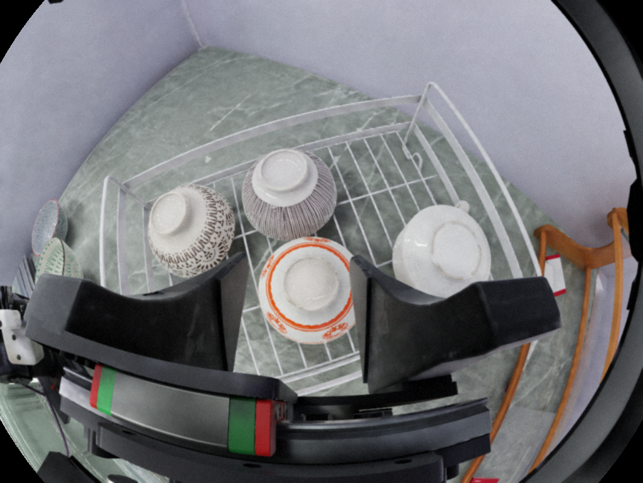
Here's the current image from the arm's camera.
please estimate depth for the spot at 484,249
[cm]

22.9 cm

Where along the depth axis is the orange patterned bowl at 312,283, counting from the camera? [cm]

20.9 cm

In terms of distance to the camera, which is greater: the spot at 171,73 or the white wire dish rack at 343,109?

the spot at 171,73

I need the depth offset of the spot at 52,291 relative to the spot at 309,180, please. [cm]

-21.7 cm

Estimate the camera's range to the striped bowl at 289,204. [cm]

24.4 cm

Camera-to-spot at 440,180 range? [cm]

36.1 cm

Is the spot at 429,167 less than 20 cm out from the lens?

no

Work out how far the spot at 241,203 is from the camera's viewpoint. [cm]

34.6 cm

